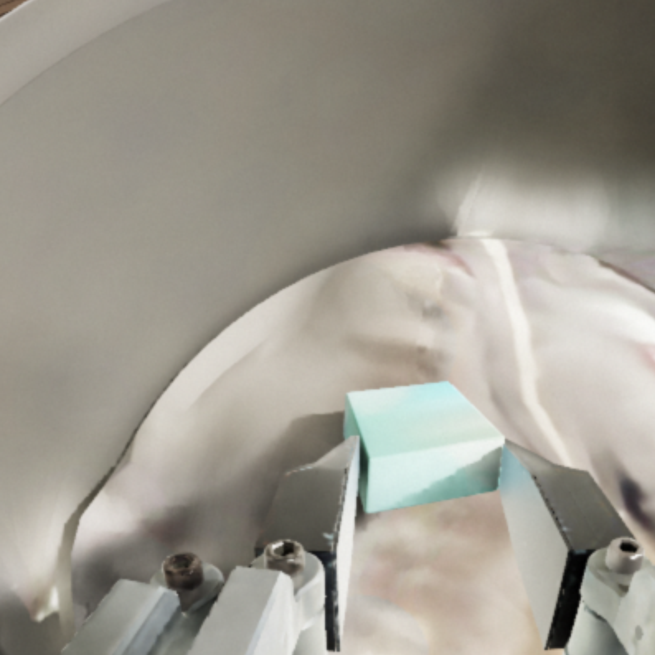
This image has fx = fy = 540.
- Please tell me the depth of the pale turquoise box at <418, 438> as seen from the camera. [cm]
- About 12.2 centimeters.
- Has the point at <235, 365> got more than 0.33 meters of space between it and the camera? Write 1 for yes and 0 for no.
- 0
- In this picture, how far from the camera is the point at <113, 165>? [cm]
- About 14.3 centimeters.
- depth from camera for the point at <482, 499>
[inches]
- About 5.6 inches.
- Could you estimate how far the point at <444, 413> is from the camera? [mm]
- About 134 millimeters.
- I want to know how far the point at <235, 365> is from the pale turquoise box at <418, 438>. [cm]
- About 11.4 centimeters.
